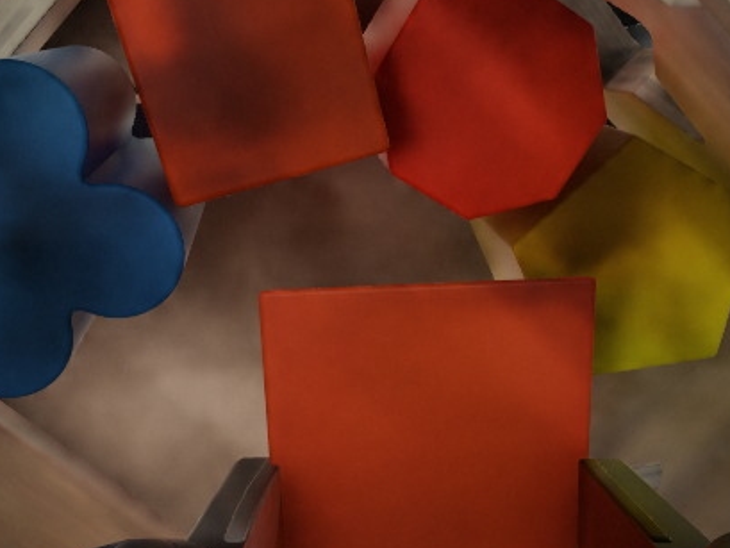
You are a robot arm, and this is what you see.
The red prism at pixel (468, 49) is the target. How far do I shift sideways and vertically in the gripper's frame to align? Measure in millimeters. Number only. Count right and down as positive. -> 6, -65
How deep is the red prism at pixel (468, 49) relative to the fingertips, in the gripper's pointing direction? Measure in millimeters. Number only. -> 14
